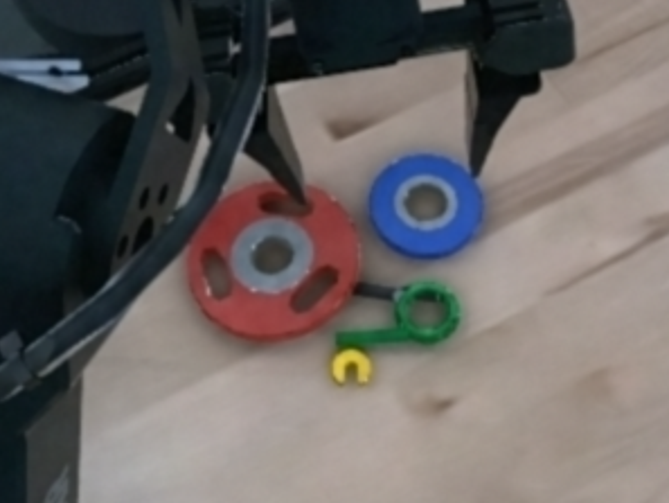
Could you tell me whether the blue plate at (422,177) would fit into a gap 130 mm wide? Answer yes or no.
yes

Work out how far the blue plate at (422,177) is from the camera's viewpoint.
717 mm

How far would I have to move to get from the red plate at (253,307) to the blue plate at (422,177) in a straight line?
124 mm

